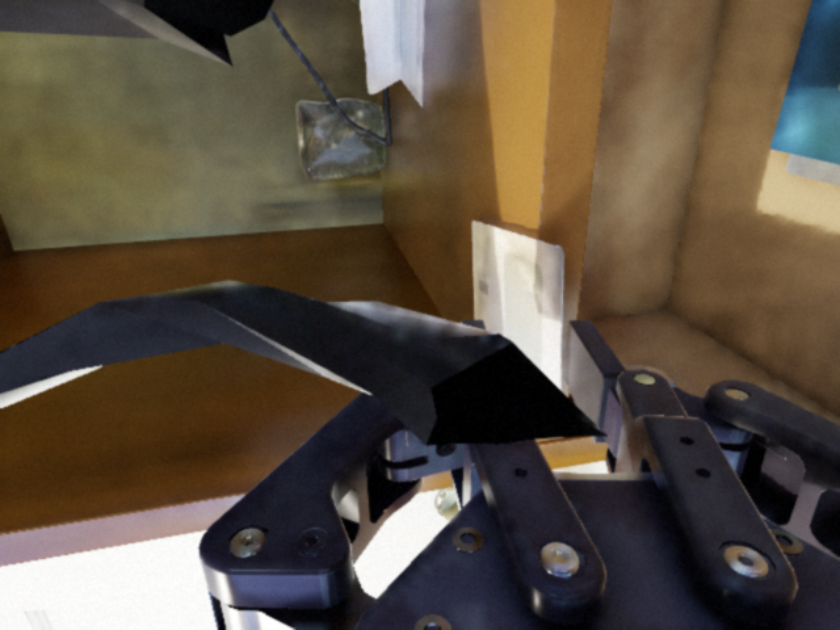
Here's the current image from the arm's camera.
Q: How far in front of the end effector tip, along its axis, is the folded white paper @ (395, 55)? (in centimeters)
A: approximately 23.8 cm
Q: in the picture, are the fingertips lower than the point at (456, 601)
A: no
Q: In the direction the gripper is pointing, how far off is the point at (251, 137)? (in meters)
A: approximately 0.358 m
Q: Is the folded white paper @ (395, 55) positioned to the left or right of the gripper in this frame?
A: left
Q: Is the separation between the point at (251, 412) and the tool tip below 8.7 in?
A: yes
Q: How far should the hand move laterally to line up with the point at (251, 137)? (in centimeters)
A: 20.2 cm to the left
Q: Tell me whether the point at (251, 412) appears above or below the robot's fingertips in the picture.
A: below
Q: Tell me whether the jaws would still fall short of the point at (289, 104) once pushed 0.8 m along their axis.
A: no
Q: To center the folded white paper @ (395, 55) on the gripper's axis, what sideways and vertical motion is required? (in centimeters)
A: 5.7 cm to the left, then 10.2 cm up
